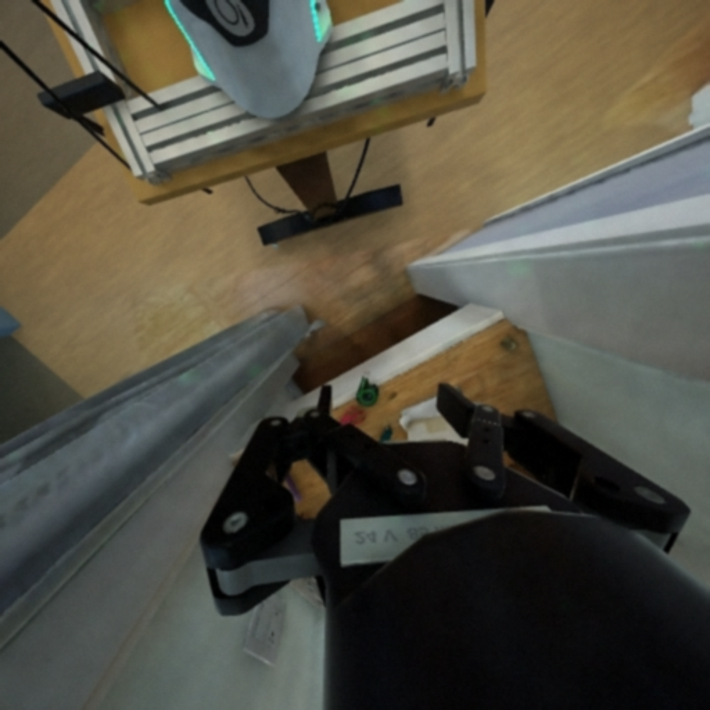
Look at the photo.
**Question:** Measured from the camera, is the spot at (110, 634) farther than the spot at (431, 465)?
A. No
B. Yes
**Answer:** B

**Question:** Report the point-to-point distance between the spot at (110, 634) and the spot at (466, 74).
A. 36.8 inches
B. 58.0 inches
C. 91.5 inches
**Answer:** A

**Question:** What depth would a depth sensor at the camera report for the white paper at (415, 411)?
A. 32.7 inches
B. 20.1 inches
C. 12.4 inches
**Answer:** B

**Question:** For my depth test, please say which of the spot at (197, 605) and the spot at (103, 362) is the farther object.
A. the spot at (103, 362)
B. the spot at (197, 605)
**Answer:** A

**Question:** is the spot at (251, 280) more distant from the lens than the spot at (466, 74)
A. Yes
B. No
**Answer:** A

